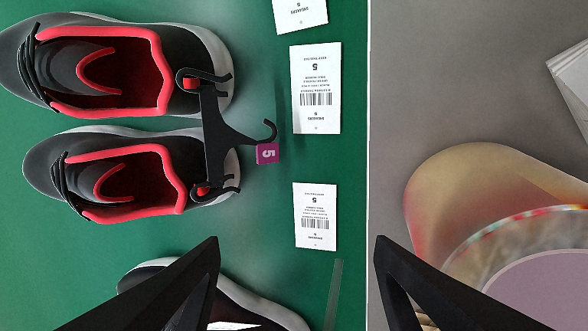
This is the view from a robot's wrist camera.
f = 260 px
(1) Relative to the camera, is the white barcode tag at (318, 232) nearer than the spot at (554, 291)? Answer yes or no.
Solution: No.
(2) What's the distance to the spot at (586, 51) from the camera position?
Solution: It's roughly 161 millimeters from the lens.
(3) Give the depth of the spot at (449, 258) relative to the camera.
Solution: I'd say 128 millimeters.
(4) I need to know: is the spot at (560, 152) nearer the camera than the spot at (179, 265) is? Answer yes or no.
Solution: No.
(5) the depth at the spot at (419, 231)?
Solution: The depth is 174 millimeters.
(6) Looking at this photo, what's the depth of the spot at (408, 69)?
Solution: About 205 millimeters.
